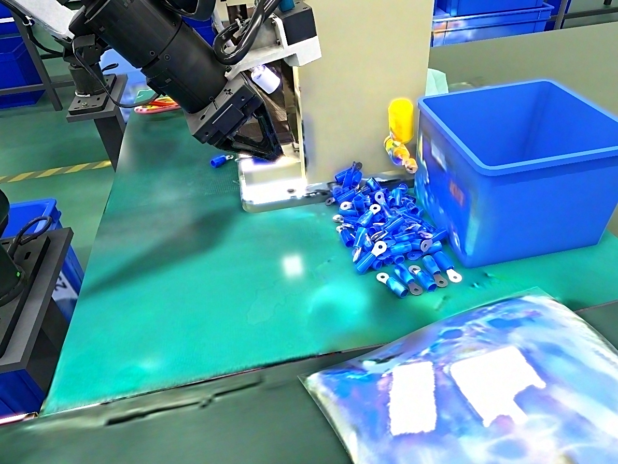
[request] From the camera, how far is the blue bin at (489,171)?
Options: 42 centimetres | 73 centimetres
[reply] 42 centimetres
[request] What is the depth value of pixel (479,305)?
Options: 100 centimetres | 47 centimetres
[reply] 47 centimetres
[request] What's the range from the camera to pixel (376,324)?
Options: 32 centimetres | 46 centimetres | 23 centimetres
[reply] 46 centimetres
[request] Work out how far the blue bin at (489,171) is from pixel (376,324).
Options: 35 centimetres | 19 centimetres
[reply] 19 centimetres
